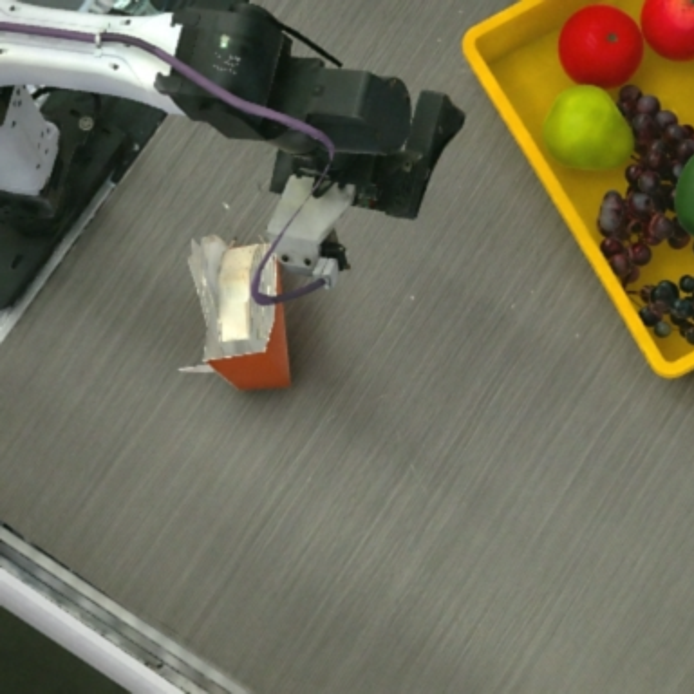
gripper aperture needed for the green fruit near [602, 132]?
0.07 m or so.
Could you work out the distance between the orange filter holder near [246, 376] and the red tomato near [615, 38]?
approx 0.45 m
